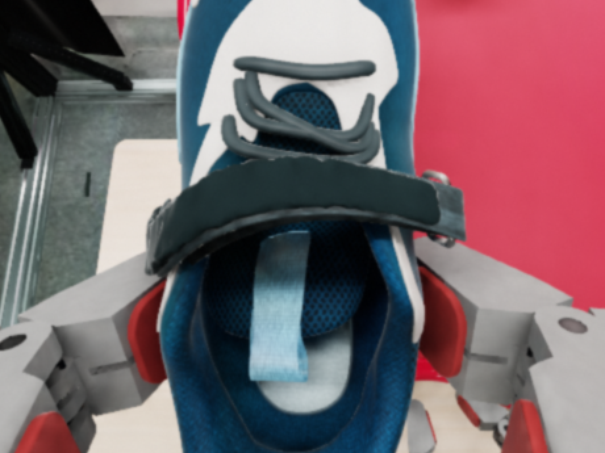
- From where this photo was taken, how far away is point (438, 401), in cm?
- roughly 50.6 centimeters
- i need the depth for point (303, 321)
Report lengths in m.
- roughly 0.113 meters
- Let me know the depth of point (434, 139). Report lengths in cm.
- roughly 20.2 centimeters
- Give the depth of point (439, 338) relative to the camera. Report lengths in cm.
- roughly 10.6 centimeters
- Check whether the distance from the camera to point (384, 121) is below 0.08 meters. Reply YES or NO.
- NO
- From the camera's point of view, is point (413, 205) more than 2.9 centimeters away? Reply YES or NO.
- YES
